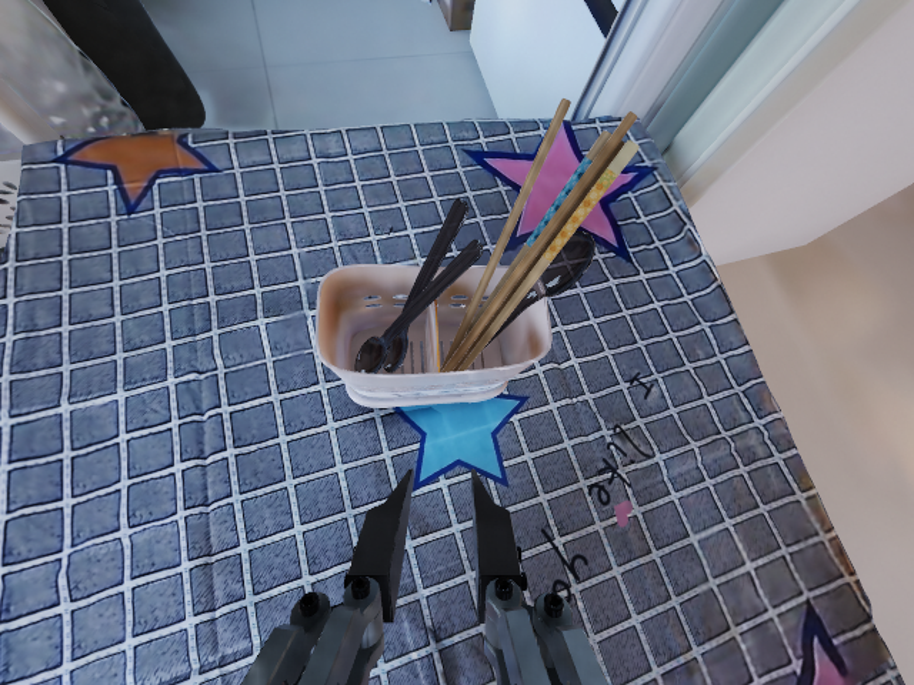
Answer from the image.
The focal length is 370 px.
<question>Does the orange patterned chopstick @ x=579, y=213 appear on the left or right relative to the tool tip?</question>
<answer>right</answer>
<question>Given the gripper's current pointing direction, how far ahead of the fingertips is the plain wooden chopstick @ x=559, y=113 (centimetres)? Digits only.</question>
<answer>10.8</answer>
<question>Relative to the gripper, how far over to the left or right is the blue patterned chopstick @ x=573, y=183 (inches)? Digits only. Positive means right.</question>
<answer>3.2</answer>
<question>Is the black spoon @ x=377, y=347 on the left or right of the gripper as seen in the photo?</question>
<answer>left</answer>
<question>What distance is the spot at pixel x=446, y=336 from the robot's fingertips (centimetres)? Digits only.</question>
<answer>21.6</answer>
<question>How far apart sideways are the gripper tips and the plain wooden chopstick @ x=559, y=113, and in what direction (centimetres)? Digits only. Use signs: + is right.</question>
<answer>6.7</answer>
